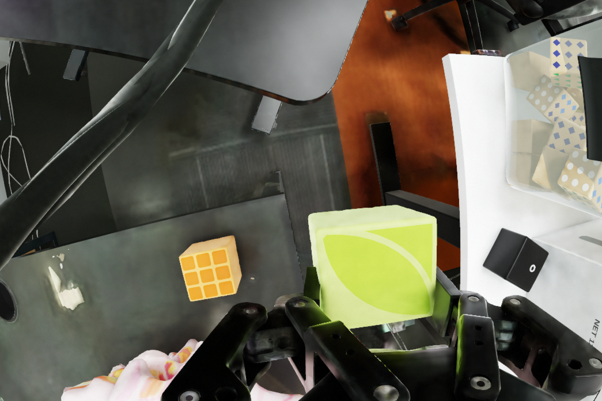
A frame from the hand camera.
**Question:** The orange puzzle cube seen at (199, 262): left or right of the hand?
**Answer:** left

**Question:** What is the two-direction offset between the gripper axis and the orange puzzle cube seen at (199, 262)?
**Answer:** left: 0.153 m / down: 0.049 m

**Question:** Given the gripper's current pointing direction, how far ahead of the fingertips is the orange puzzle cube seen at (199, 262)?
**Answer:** approximately 0.141 m

